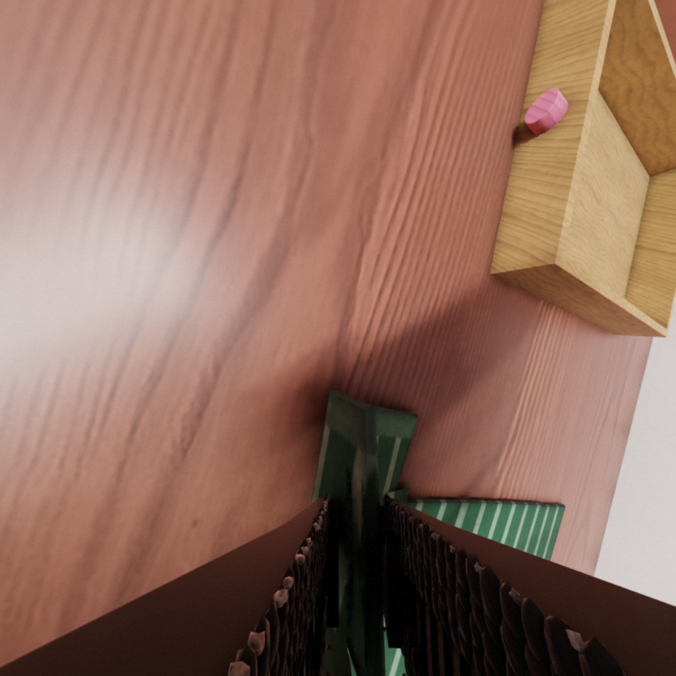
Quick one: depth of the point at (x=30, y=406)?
about 2.9 inches

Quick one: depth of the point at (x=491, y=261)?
about 6.6 inches

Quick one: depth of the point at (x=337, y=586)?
about 2.1 inches

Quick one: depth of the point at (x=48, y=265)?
about 2.9 inches

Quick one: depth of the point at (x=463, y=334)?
about 6.4 inches

